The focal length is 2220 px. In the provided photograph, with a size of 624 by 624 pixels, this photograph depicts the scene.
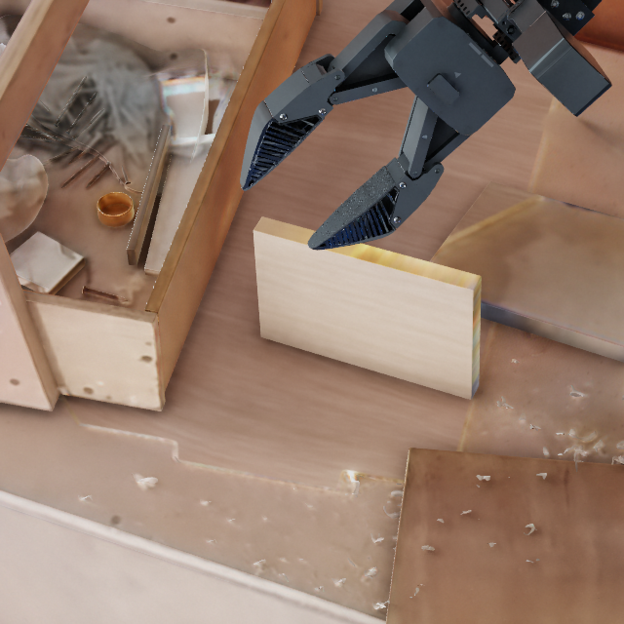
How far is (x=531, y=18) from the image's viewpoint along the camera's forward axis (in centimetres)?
129.7

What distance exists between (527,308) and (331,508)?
8.79 inches

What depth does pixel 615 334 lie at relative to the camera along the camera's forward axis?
5.237ft

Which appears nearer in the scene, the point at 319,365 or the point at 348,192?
the point at 319,365

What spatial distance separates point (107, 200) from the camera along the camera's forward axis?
1710mm

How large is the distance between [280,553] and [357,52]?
35.2cm

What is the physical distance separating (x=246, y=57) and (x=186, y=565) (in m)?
0.48

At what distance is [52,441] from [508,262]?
0.36m

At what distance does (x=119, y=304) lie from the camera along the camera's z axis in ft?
5.38

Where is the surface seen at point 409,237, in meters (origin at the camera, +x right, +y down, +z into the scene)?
(0.074, -0.057, 1.696)

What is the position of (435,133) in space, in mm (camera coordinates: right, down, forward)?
(78, -113, 1401)

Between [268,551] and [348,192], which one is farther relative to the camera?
[348,192]

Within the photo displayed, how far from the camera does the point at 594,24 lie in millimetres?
1870

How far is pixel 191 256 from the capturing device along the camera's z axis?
5.231ft

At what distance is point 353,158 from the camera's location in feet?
5.78

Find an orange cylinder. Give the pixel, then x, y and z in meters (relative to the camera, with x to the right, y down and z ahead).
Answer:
(107,206), at (-0.158, -0.082, 1.712)

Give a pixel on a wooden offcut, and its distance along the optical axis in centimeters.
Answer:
(370, 325), 156.7 centimeters

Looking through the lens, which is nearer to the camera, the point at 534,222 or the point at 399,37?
the point at 399,37

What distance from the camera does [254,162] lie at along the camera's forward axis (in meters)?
1.38
